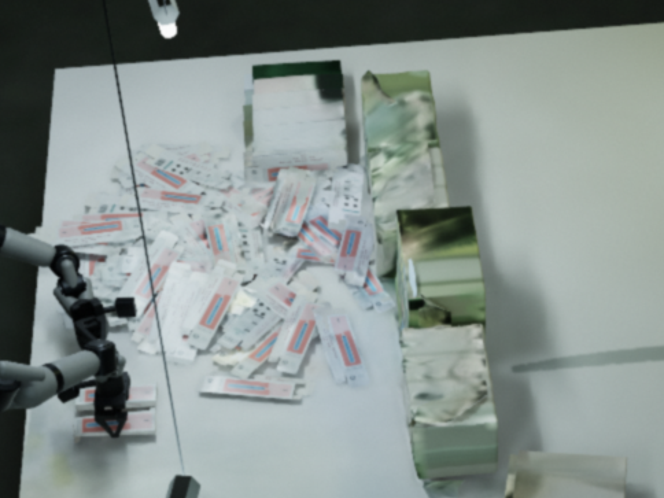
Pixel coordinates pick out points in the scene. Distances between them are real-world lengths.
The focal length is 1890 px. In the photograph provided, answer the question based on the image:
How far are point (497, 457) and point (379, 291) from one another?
0.60 meters

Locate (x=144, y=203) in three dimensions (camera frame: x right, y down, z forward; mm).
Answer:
(-446, -108, 4485)

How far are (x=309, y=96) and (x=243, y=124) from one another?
178 mm

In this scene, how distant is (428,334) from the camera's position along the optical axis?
12.878 ft

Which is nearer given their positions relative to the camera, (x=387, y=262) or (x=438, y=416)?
(x=438, y=416)

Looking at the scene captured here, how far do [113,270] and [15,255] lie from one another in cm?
29.0

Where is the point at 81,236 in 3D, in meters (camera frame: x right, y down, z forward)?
(-0.579, -0.029, 4.361)

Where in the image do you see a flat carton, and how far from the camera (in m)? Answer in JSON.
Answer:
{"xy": [194, 150], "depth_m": 4.649}

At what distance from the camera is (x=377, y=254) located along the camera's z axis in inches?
166.64

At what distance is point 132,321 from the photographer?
4.21 metres

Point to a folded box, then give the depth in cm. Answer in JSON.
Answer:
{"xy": [143, 417], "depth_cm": 394.9}

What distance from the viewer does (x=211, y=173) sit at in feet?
15.01

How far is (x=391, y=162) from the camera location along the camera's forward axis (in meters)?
4.36

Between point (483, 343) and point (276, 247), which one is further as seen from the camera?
point (276, 247)

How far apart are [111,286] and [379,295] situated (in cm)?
60.5

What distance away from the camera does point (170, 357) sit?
4.12 m

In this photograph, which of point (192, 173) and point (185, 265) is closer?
point (185, 265)

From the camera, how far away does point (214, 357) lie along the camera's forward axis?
4111 mm

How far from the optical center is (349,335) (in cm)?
412.9
